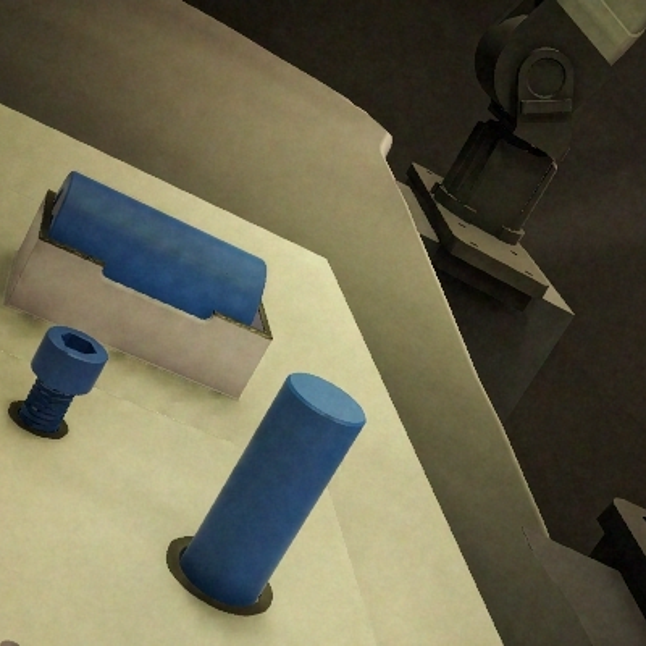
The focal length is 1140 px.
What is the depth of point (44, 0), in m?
0.718
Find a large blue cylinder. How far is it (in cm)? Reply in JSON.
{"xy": [202, 265], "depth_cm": 30.1}
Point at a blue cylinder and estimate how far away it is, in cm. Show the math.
Position in the image: (228, 546)
Endpoints: (206, 594), (335, 384)
Size in pixels = √((335 - 206)² + (594 - 384)²) = 246 px
Physical size ≈ 4.4 cm
Depth = focal length · physical size / size in pixels = 1140 · 4.4 / 246 = 20.4 cm
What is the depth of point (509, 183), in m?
0.740
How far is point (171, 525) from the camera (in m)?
0.219
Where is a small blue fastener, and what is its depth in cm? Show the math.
Position in the image: (67, 372)
Endpoints: (34, 429), (83, 332)
Size in pixels = √((83 - 34)² + (429 - 332)²) = 109 px
Physical size ≈ 2.1 cm
Depth = focal length · physical size / size in pixels = 1140 · 2.1 / 109 = 22.0 cm
